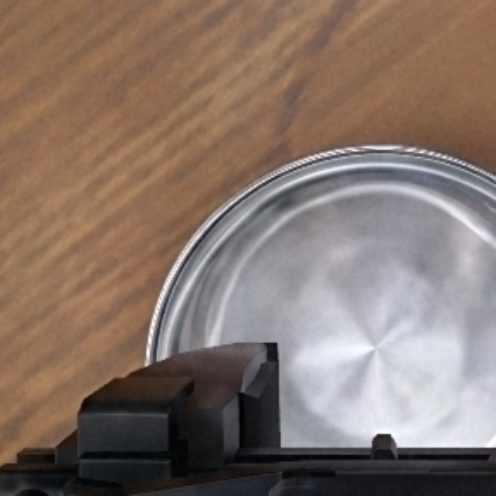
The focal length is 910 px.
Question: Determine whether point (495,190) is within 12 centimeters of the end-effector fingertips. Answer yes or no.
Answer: yes

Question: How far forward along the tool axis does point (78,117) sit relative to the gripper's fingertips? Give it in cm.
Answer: 6.4 centimeters

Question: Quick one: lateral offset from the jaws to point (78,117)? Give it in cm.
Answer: 7.6 centimeters to the left

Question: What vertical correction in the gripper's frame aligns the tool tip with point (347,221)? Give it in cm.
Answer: 2.7 centimeters up

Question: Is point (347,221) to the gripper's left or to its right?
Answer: left

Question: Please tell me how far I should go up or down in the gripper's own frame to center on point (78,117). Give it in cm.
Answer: 5.2 centimeters up

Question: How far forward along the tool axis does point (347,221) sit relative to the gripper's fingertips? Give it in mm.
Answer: 66 millimeters

